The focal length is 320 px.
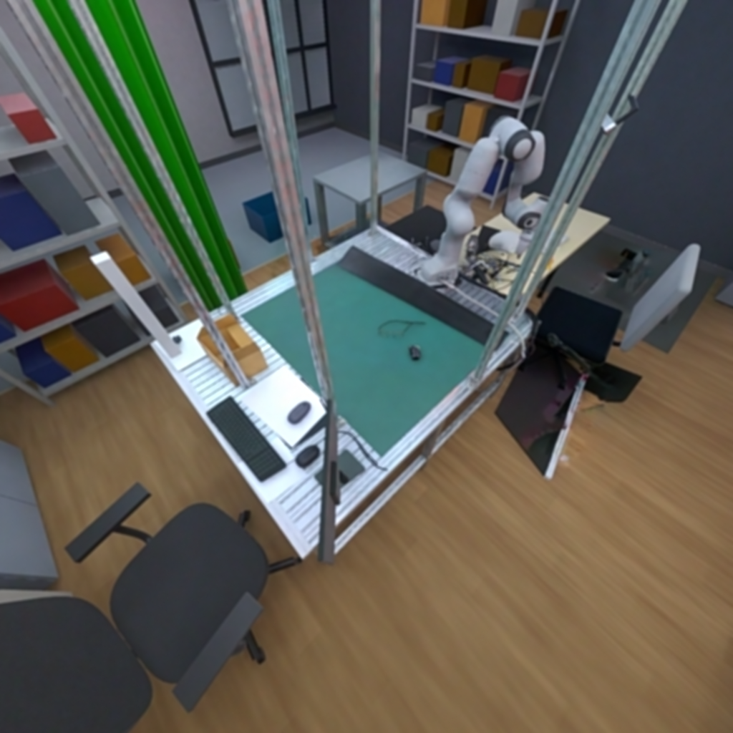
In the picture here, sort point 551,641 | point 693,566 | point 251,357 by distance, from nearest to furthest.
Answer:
1. point 251,357
2. point 551,641
3. point 693,566

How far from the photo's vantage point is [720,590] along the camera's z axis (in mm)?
1518

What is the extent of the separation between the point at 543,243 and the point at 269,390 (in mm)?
1094

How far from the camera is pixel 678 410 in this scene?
2098mm

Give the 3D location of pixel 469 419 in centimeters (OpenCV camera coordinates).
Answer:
(67.8, 34.5, 207.3)

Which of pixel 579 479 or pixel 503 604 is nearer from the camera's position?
pixel 503 604

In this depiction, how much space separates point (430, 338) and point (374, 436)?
56.2 centimetres

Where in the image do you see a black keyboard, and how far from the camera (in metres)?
(232, 415), 1.241 metres

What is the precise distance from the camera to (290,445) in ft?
3.883

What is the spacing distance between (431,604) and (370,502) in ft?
1.775

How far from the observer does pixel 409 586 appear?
5.046 feet

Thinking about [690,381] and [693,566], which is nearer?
[693,566]

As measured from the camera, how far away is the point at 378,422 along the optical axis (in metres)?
1.238

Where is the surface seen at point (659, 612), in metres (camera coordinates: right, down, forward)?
(1.364, 1.144, 1.472)

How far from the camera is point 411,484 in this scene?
182.5 cm

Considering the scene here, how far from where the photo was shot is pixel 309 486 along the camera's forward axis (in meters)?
1.097

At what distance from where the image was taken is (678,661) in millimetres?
1372

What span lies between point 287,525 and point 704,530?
2.174 meters
